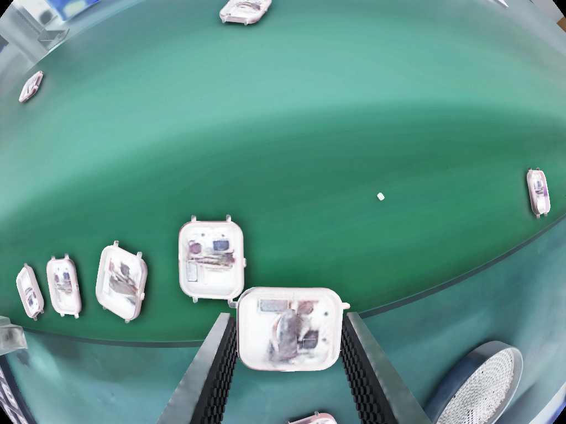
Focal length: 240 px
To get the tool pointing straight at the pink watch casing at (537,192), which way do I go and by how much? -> About 25.6 cm right and 6.9 cm up.
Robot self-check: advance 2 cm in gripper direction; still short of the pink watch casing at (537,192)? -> yes
